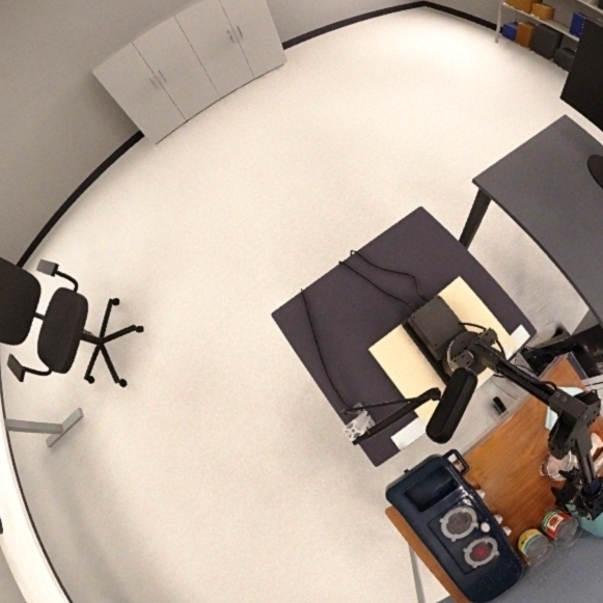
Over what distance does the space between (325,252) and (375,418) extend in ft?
3.534

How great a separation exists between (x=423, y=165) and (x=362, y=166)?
1.271ft

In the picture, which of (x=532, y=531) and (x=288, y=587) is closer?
(x=532, y=531)

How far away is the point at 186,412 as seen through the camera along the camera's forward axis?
1.473m

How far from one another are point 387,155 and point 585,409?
71.68 inches

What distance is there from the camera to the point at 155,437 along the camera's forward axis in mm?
1469

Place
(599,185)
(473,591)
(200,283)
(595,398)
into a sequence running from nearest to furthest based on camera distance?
(595,398)
(473,591)
(599,185)
(200,283)

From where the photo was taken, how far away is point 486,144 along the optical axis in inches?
61.45

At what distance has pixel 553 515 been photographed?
0.397 metres

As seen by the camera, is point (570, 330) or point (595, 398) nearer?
point (595, 398)

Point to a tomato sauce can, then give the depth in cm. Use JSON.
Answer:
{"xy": [553, 519], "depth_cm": 38.4}

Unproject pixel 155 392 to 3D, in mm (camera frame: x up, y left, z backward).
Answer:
(-534, 863, -1561)

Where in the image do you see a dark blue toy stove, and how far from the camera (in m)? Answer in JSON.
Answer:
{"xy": [422, 492], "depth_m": 0.534}

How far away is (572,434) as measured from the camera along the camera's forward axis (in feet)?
0.823

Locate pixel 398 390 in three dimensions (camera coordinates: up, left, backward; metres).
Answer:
(-0.207, -0.223, -0.647)

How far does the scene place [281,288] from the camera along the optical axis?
157.0cm

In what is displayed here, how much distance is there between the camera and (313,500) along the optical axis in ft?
3.856

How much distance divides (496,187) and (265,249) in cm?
125.2

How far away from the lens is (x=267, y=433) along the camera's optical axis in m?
1.338
